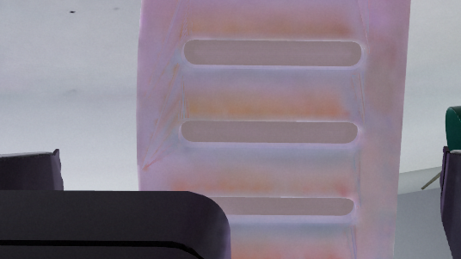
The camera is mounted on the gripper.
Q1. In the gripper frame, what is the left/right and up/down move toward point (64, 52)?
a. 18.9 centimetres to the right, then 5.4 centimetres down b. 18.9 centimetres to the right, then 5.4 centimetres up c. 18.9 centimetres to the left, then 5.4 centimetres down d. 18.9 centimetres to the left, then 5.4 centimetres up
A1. c

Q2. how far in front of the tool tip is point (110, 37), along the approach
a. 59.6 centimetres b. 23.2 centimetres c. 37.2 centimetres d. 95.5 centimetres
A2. c

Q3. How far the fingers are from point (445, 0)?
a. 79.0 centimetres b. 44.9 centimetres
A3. b

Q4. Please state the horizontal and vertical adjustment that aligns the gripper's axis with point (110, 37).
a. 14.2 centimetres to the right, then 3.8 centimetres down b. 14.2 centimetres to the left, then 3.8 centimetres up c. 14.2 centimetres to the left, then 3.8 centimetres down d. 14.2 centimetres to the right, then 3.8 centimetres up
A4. c

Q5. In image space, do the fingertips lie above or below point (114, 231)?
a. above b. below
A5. a

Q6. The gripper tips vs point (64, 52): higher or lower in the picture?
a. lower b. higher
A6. a

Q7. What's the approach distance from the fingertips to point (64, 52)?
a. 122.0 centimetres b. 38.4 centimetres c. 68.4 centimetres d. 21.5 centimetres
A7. b

